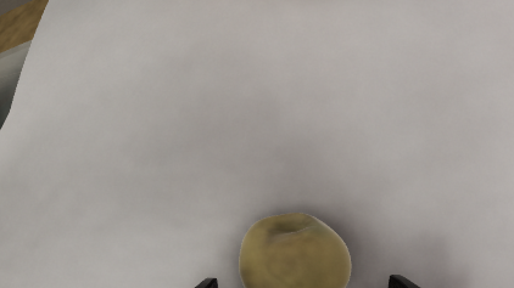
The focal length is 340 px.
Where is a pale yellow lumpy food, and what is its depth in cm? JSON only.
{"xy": [302, 258], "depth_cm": 14.9}
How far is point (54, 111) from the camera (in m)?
0.24
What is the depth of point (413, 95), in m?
0.24
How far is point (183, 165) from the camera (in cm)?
21.9
